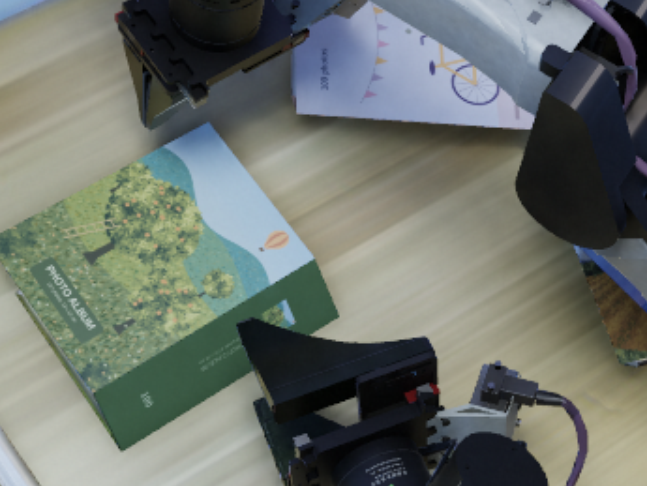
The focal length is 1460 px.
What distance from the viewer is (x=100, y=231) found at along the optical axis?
1005mm

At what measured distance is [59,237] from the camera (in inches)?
39.41

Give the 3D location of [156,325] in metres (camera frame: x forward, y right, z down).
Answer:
(0.975, -0.110, 0.055)

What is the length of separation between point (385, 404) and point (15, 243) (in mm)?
288

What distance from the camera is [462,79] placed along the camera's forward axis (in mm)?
1071

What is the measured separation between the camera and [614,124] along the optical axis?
0.713m

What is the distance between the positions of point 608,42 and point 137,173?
1.262 feet

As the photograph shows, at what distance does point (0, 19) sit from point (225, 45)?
0.246 m

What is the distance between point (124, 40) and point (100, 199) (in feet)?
0.427

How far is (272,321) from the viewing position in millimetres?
1003

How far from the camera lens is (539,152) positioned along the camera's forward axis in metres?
0.738

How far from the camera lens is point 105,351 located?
3.165 ft

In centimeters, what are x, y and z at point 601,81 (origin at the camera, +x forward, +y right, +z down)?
(69.6, 13.3, -7.8)

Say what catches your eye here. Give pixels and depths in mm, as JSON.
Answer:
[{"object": "green garden photo album", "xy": [205, 241], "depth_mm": 1006}]

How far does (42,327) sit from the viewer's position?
3.273 feet
